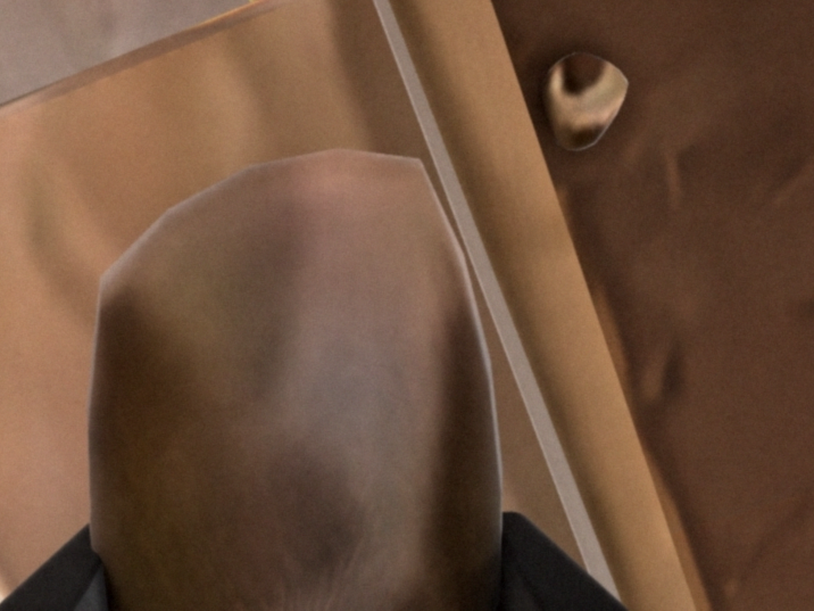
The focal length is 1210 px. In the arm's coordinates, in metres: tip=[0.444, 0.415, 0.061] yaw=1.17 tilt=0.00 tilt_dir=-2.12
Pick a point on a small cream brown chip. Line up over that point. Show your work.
Small cream brown chip: at (579, 95)
Going straight down, the gripper lands at: (309, 292)
Gap right in the image ≈ 0.083 m
Gap up in the image ≈ -0.050 m, after correcting for the viewing angle (in raw pixels, the point is above the landing spot)
Image right, in the arm's axes = (cos(yaw), sin(yaw)) = (cos(1.17), sin(1.17)) = (0.390, 0.921)
Image up, in the arm's axes = (-sin(yaw), cos(yaw)) = (-0.921, 0.390)
Move = gap right · image right + gap up · image up = 0.083 · (0.390, 0.921) + (-0.050) · (-0.921, 0.390) = (0.078, 0.057) m
Goal = tip + move = (0.444, 0.415) + (0.078, 0.057) = (0.522, 0.472) m
Length of the move = √(0.078² + 0.057²) = 0.097 m
Lined up to begin with (within 0.02 m)? 0.097 ≥ 0.02, so no
